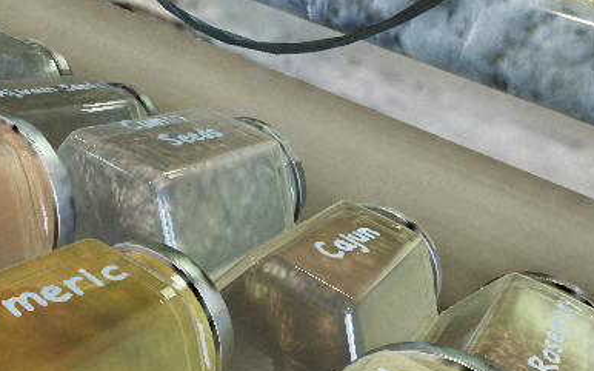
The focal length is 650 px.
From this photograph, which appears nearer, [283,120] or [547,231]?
[547,231]

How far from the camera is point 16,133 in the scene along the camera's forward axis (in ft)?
0.669

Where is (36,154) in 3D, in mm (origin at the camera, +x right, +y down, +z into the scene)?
(-83, -10, 201)

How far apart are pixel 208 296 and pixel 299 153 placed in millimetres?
170

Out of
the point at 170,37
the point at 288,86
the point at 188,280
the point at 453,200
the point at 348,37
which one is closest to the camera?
the point at 188,280

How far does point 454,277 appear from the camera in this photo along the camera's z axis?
0.312 meters

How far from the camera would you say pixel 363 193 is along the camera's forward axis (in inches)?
12.78

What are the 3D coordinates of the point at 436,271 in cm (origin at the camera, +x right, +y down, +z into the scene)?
(5.3, 3.3, 25.2)

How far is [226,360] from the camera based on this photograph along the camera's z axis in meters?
0.178

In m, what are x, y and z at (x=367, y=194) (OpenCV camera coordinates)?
(0.034, 0.004, 0.324)

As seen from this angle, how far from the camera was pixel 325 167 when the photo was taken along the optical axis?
1.087ft

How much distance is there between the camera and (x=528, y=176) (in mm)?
287

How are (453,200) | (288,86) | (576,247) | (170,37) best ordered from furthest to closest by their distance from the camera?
(170,37) → (288,86) → (453,200) → (576,247)

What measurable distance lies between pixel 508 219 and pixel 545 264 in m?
0.024

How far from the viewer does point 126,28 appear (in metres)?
0.372

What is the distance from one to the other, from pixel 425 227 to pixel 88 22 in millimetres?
235

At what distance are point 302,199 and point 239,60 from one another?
0.101 m

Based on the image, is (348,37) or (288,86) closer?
(348,37)

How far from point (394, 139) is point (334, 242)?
113mm

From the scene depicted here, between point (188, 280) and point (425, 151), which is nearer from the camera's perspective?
point (188, 280)

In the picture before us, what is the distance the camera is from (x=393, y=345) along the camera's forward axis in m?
0.169

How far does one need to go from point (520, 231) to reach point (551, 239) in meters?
0.013

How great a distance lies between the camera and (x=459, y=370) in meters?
0.156
